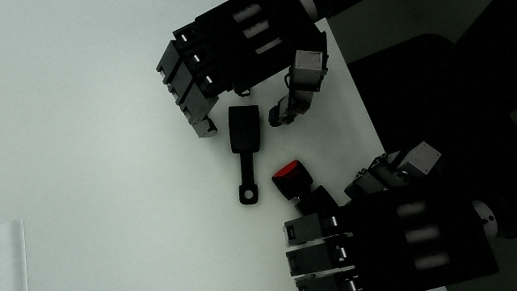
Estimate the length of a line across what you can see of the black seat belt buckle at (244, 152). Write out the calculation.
Physical size ~ 15.7 cm
Opposite edges: (244, 106), (244, 204)
Size in pixels = 204 - 106 = 98 px
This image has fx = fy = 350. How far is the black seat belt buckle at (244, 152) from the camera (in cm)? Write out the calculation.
Depth = focal length * physical size / size in pixels = 350 * 15.7 / 98 = 56.1 cm
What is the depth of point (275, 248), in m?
0.528
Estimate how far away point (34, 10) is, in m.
0.675
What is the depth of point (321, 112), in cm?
60.8
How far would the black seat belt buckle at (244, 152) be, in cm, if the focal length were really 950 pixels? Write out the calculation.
Depth = focal length * physical size / size in pixels = 950 * 15.7 / 98 = 152.2 cm
